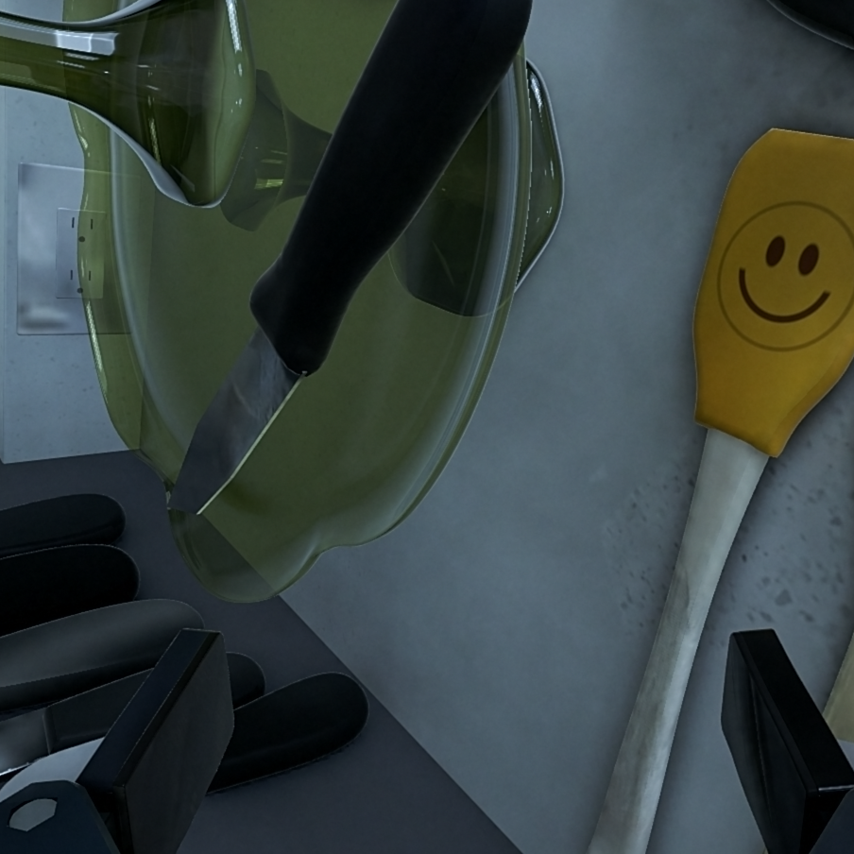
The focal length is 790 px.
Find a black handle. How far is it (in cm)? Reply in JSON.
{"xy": [312, 709], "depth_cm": 39.9}
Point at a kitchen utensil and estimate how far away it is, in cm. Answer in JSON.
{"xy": [826, 199], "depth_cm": 23.1}
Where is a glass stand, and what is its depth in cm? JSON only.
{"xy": [167, 55], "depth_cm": 25.6}
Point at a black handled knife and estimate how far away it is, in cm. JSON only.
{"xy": [419, 62], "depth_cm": 16.4}
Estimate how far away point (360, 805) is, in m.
0.370
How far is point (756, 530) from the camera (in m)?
0.266
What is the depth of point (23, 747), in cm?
35.5
